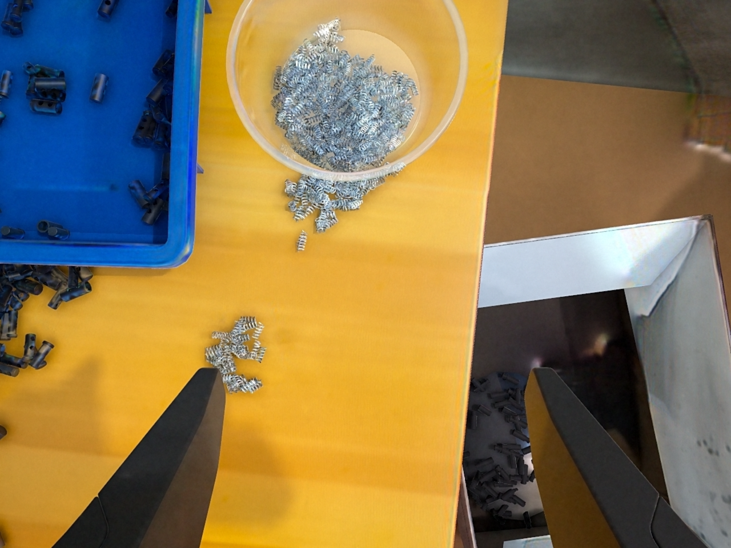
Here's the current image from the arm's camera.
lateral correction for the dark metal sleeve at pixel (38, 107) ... left
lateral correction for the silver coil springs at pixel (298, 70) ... left
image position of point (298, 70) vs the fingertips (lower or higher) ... higher
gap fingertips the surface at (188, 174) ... 26 centimetres
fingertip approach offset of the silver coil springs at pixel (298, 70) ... 30 centimetres
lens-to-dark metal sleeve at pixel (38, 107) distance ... 41 centimetres
